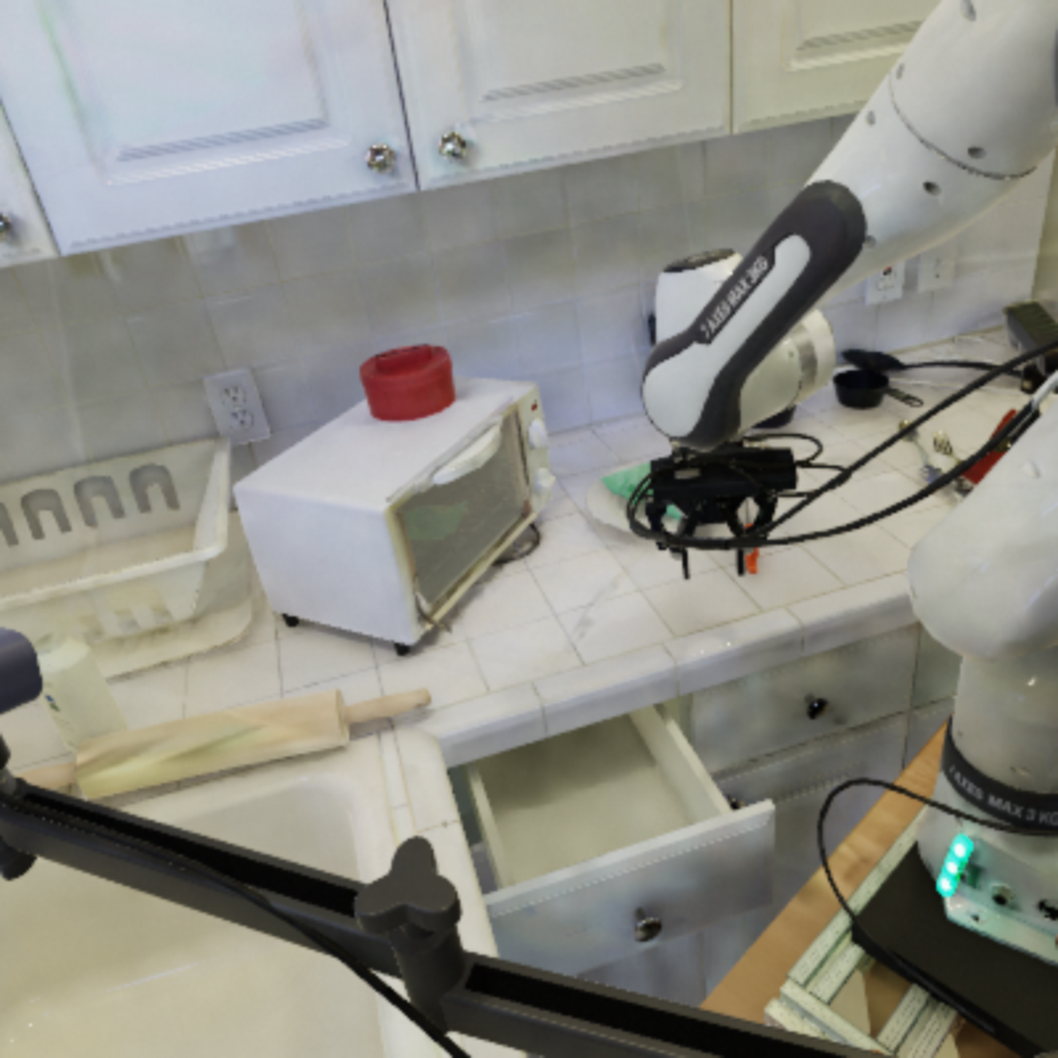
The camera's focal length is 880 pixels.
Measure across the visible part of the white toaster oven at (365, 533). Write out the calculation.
True size ≈ 41.1 cm
Opposite edges: (256, 570), (549, 472)
Apparent size = √((549 − 256)² + (570 − 472)²) = 309 px
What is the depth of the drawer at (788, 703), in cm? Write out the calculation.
True size ≈ 30.3 cm
Opposite edges: (690, 736), (914, 663)
Apparent size = √((914 − 690)² + (736 − 663)²) = 236 px
Distance from the camera = focal length × true size / apparent size = 880 × 30.3 / 236 = 113.0 cm
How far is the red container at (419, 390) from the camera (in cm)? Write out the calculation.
True size ≈ 11.3 cm
Opposite edges: (365, 389), (452, 377)
Apparent size = √((452 − 365)² + (389 − 377)²) = 88 px
Distance from the camera = focal length × true size / apparent size = 880 × 11.3 / 88 = 113.0 cm
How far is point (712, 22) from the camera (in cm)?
97.0
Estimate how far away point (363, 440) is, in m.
1.09
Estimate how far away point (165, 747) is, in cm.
87.5
